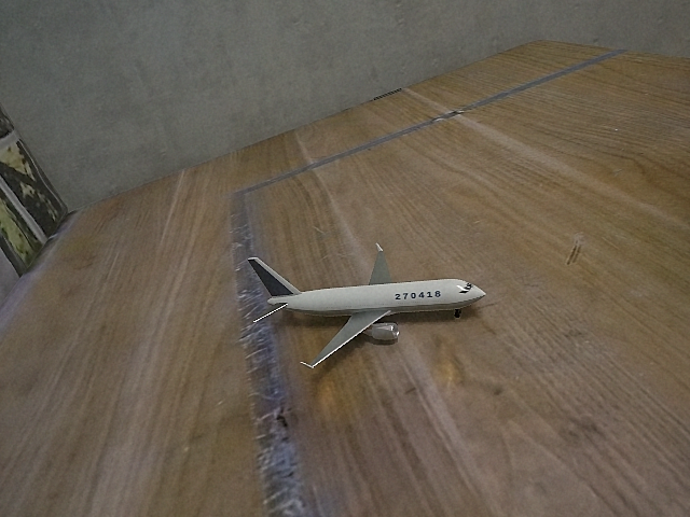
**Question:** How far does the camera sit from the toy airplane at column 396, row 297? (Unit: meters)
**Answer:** About 0.353 m.

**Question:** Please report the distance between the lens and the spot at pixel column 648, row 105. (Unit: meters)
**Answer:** I'd estimate 0.548 m.

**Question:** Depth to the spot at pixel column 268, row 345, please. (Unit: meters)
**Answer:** Maybe 0.390 m.

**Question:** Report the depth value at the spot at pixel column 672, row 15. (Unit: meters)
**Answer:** Estimated at 0.955 m.

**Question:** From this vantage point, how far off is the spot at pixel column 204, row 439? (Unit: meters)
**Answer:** It's 0.326 m away.

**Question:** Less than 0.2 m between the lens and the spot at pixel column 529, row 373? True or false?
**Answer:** false

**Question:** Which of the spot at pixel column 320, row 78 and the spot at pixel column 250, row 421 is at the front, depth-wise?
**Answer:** The spot at pixel column 250, row 421 is nearer the lens.

